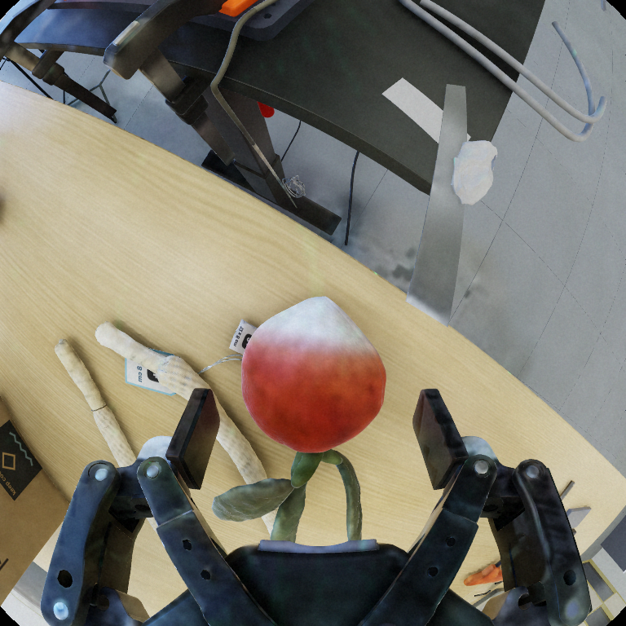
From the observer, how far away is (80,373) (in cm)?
17.6

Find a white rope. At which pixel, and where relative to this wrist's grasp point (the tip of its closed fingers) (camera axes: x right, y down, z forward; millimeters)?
[182, 374], offset (-86, 7, 47)

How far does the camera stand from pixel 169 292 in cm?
18.0

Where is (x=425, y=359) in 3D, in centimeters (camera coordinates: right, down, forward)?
(7.8, 3.3, 19.5)

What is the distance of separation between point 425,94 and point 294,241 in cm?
12.5

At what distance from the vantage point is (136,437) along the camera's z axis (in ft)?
0.663

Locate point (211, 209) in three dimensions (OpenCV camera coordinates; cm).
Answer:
(-6.4, -6.5, 17.1)

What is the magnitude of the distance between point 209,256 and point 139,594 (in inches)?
22.21

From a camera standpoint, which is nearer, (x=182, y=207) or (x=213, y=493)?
(x=182, y=207)

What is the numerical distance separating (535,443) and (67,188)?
0.481 metres

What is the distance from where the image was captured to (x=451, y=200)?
147 mm

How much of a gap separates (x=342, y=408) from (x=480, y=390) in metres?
0.144

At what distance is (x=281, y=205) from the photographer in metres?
1.052

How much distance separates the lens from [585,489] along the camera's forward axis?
9.87 inches

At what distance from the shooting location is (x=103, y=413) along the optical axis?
0.185m

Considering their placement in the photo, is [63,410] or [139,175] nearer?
[139,175]

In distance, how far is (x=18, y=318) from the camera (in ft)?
0.586

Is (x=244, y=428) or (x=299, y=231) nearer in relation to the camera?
(x=299, y=231)
